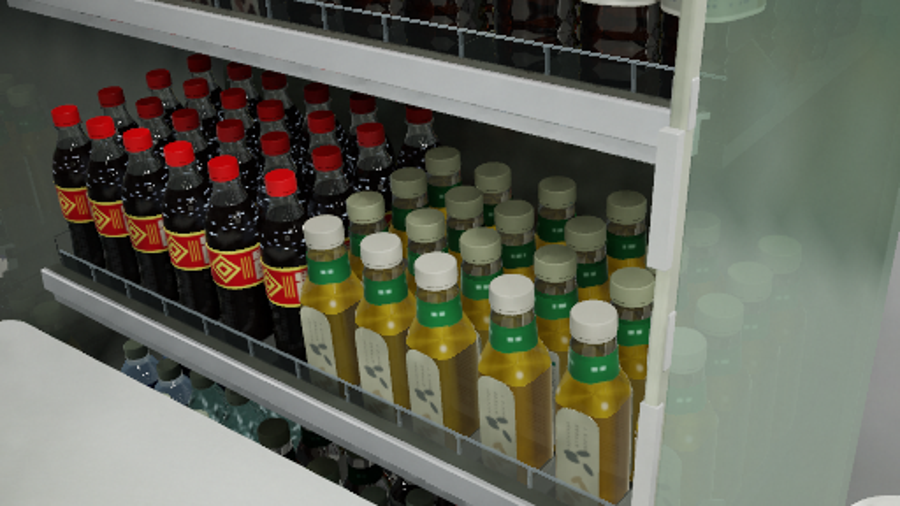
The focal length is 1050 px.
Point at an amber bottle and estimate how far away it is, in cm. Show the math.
Position in the image: (587, 396)
Edge pixels: (555, 402), (631, 402)
Span in the image = 631 - 555 = 76 px
Physical span ≈ 6.2 cm
Depth = focal length · physical span / span in the image = 1050 · 6.2 / 76 = 85.7 cm
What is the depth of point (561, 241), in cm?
105.3
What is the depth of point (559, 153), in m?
1.210
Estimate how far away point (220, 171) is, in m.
1.062
